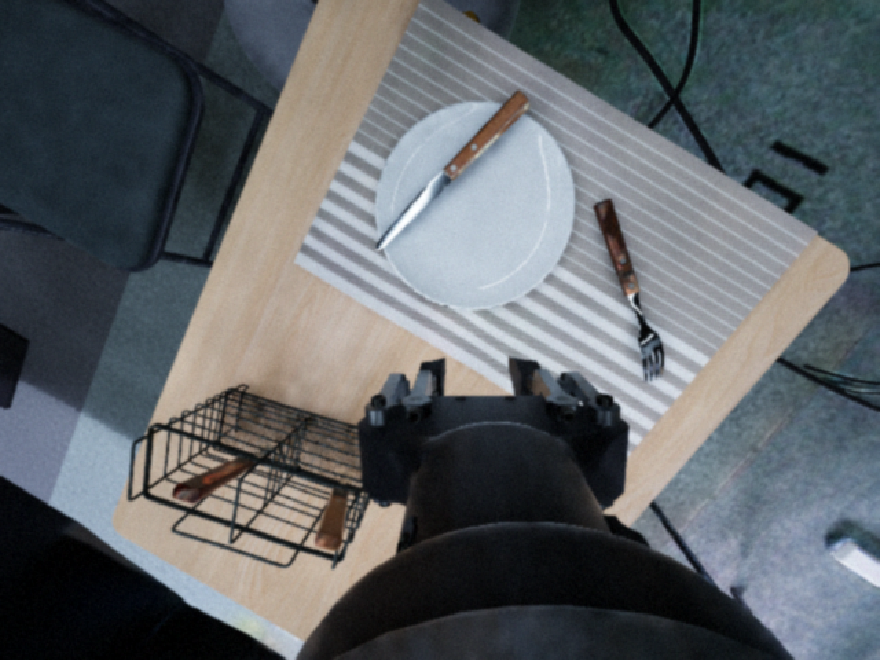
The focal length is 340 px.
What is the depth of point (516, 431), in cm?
8.8
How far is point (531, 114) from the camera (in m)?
0.344
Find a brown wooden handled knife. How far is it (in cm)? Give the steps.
Location: (486, 134)
Opposite edges: (375, 247), (526, 96)
Span in the image = sqrt((526 - 375)^2 + (247 - 96)^2) = 214 px
Physical span: about 20.1 cm
Depth = focal length * physical span / span in the image = 340 * 20.1 / 214 = 31.9 cm
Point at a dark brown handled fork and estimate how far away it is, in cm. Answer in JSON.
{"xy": [611, 230], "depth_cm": 34.5}
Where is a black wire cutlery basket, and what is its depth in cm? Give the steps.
Location: (336, 561)
Opposite edges: (143, 436), (365, 510)
Span in the image = sqrt((365 - 143)^2 + (510 - 436)^2) = 234 px
Physical span: about 22.8 cm
Depth = focal length * physical span / span in the image = 340 * 22.8 / 234 = 33.1 cm
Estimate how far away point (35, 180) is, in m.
0.594
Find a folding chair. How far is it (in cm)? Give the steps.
Location: (127, 128)
Opposite edges: (73, 244), (146, 27)
Span in the image = sqrt((146 - 73)^2 + (244 - 27)^2) = 229 px
Physical span: about 40.8 cm
Depth = focal length * physical span / span in the image = 340 * 40.8 / 229 = 60.6 cm
